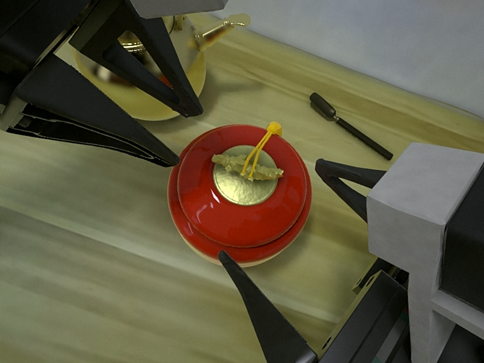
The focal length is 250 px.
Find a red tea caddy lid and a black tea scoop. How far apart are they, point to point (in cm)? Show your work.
Red tea caddy lid: pixel (253, 207), depth ~ 18.0 cm
Black tea scoop: pixel (313, 97), depth ~ 35.9 cm
Gap across the image ~ 15.3 cm
Depth gap = 35.9 - 18.0 = 17.9 cm
Straight-line distance = sqrt(gap across the image**2 + depth gap**2) = sqrt(15.3**2 + 17.9**2) = 23.5 cm
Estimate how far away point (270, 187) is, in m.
0.186
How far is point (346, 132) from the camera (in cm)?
36.1
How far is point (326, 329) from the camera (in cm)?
26.4
